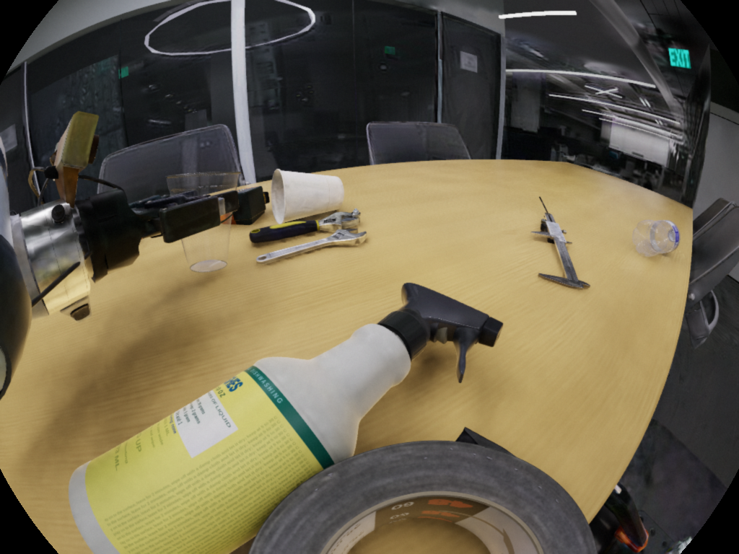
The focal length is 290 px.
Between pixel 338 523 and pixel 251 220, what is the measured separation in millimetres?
461

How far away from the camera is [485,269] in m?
0.315

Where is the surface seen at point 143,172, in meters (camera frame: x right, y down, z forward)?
(-0.689, -0.321, 0.645)

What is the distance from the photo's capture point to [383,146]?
3.209ft

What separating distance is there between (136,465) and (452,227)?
17.44 inches

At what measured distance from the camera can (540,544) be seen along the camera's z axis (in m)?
0.056

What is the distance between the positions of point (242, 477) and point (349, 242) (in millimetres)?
312

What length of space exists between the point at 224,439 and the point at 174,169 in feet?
2.940

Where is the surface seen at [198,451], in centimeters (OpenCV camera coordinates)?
(-6.1, 6.3, 7.7)

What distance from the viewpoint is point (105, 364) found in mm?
180

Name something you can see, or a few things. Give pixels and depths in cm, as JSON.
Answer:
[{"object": "silver caliper", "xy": [551, 235], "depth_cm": 37.3}, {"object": "silver adjustable wrench", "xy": [343, 239], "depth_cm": 36.6}, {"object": "dark grey tape roll", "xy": [480, 469], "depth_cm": 8.9}, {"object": "black handled wrench", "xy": [299, 227], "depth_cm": 39.5}, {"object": "white paper cup", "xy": [286, 200], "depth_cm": 40.7}]

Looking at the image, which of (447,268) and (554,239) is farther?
(554,239)

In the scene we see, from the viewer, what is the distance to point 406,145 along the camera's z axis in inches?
40.66

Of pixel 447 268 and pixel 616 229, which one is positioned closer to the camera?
pixel 447 268

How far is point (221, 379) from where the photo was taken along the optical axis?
0.186 meters

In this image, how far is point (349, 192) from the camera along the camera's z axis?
23.82 inches

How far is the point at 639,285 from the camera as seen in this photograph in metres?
0.274

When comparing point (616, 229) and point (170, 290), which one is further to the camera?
point (616, 229)
